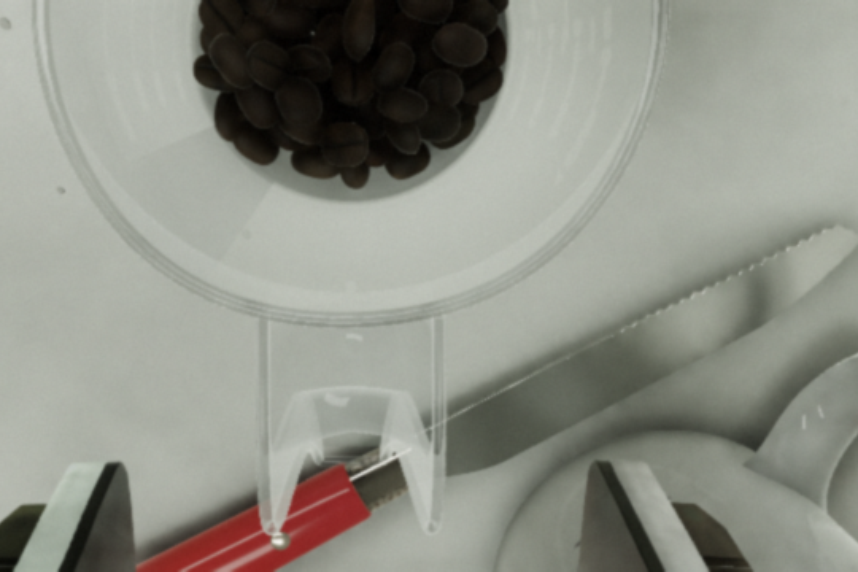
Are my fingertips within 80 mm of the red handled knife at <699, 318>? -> no
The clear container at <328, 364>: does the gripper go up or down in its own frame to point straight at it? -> You'd move up.
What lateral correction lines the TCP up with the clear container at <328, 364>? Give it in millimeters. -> Close to 4 mm to the left.
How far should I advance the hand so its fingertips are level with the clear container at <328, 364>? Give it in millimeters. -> Approx. 18 mm.
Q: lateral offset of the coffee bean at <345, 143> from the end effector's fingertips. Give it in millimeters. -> It's 2 mm to the left.
